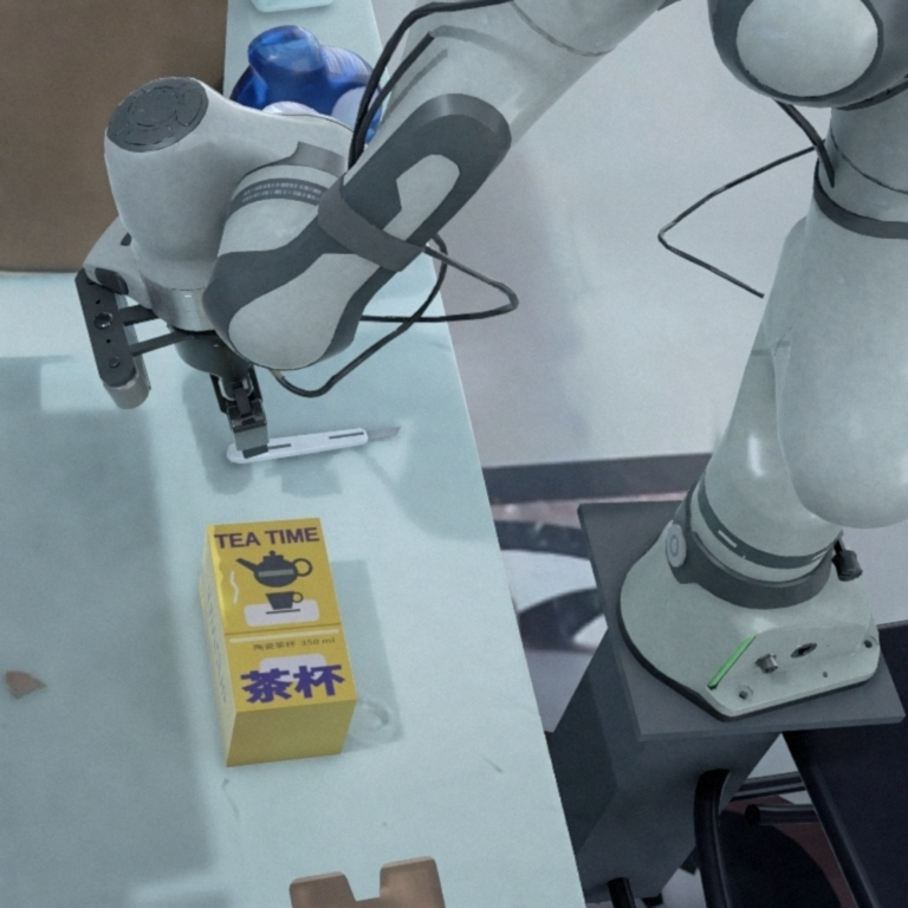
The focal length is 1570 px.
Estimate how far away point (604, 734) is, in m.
1.49
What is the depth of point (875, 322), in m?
0.95
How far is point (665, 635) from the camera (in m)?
1.27
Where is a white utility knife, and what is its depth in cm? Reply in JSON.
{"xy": [332, 439], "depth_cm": 136.7}
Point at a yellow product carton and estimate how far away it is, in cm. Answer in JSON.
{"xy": [263, 660], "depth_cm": 113.2}
